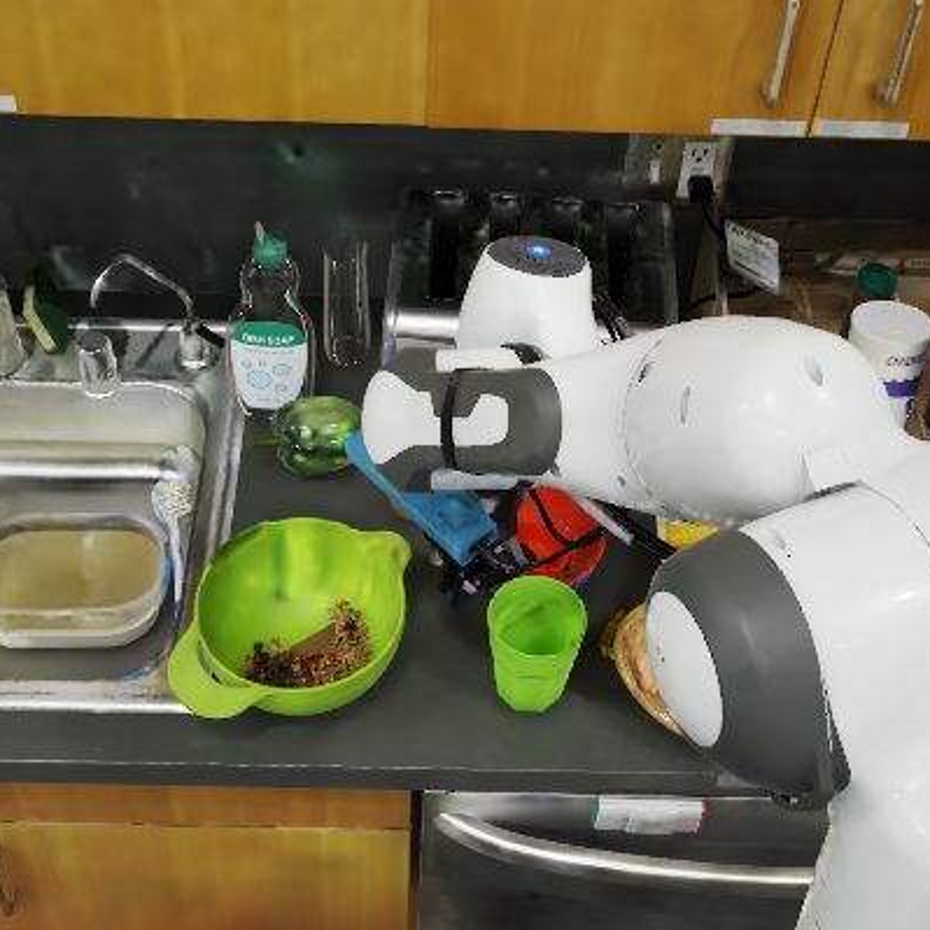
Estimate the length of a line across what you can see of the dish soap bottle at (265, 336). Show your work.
True size ≈ 8.9 cm
Opposite edges: (226, 336), (314, 336)
Size in pixels = 314 - 226 = 88 px
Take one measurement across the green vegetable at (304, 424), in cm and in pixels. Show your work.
True size ≈ 7.5 cm
Opposite edges: (304, 398), (304, 472)
Size in pixels = 472 - 398 = 74 px
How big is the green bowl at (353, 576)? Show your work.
True size ≈ 18.7 cm
Opposite edges: (193, 617), (405, 617)
Size in pixels = 405 - 193 = 212 px
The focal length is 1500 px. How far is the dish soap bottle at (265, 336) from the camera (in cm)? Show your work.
Depth = focal length × true size / size in pixels = 1500 × 8.9 / 88 = 151.7 cm
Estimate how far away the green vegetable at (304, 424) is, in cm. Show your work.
Depth = focal length × true size / size in pixels = 1500 × 7.5 / 74 = 152.0 cm
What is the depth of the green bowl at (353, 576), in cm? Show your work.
Depth = focal length × true size / size in pixels = 1500 × 18.7 / 212 = 132.3 cm
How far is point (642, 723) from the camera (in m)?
1.359
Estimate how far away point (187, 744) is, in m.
1.332
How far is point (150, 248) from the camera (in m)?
1.691
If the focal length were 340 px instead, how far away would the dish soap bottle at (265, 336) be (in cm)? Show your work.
Depth = focal length × true size / size in pixels = 340 × 8.9 / 88 = 34.4 cm
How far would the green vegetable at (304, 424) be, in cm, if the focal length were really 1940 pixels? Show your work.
Depth = focal length × true size / size in pixels = 1940 × 7.5 / 74 = 196.6 cm
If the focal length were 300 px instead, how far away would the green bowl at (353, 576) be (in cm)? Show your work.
Depth = focal length × true size / size in pixels = 300 × 18.7 / 212 = 26.5 cm
